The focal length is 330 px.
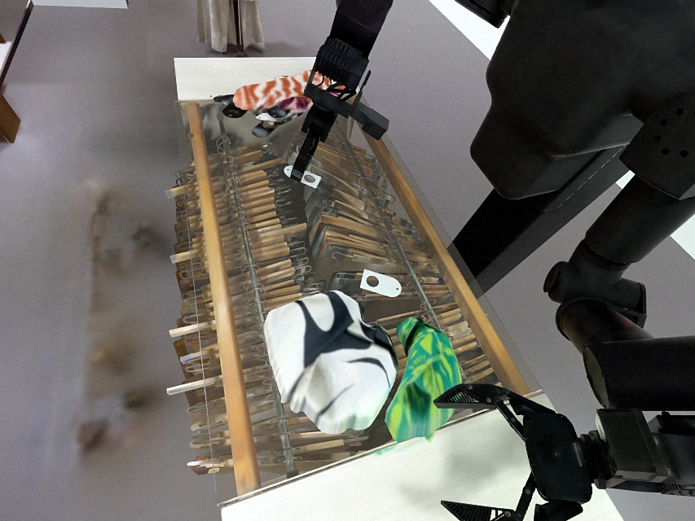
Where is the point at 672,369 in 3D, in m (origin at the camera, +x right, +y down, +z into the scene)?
(0.328, 0.112, 0.364)

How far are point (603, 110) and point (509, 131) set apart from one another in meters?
0.169

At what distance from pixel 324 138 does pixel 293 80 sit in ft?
1.709

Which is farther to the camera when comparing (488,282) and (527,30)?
(488,282)

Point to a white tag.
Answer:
(386, 290)

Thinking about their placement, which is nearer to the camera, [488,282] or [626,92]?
[626,92]

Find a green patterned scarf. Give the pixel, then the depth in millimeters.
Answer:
(410, 418), 554 millimeters

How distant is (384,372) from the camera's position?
1.894 ft

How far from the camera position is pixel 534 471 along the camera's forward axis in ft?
1.176

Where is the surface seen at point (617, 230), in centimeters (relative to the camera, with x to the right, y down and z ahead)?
(40.1, -4.4, 53.1)

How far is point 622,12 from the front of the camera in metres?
0.434

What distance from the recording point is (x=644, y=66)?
1.434 feet

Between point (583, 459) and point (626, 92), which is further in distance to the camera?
point (626, 92)

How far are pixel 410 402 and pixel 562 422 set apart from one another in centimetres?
23.0

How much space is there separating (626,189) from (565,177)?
0.632ft

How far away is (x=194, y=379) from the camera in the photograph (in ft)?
2.157

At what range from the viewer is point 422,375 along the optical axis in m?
0.572

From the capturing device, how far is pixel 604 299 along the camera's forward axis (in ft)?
1.928

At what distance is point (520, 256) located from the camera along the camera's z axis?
1.055 metres
